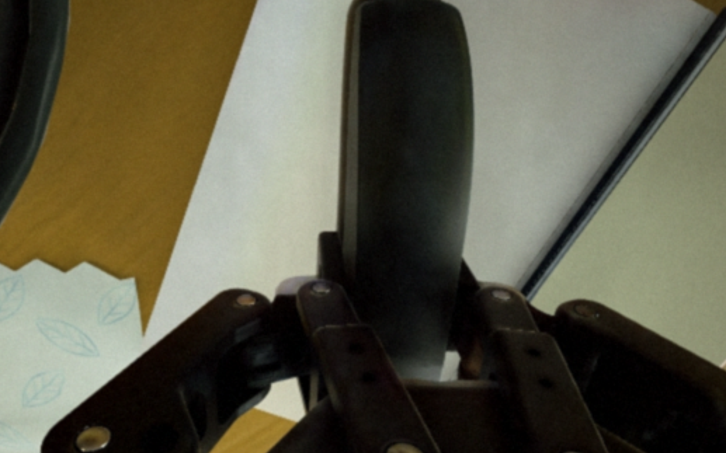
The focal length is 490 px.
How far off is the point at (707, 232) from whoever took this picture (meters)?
Somewhere near 0.236 meters.
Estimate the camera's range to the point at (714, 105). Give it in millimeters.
It's 205 millimeters away.
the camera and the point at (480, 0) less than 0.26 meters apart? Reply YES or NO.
YES
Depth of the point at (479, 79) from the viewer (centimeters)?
Maybe 19.0 centimeters.
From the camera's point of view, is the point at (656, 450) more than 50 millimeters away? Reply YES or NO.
YES
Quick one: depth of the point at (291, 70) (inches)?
Somewhere near 7.1 inches.
